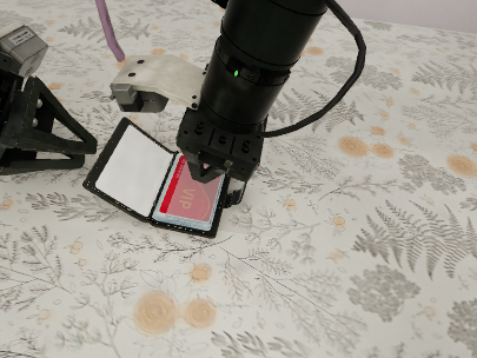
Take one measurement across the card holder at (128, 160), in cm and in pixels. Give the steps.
Actual span: about 14.2 cm
Edge pixels: (101, 152), (221, 216)
Span in pixels = sqrt((221 - 101)^2 + (216 - 152)^2) = 136 px
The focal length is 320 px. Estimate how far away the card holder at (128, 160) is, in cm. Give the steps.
Depth = focal length * actual span / span in pixels = 320 * 14.2 / 136 = 33.4 cm
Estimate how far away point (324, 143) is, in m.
0.43
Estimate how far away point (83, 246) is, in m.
0.32
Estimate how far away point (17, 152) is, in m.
0.30
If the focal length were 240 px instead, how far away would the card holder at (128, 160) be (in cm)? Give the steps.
Depth = focal length * actual span / span in pixels = 240 * 14.2 / 136 = 25.1 cm
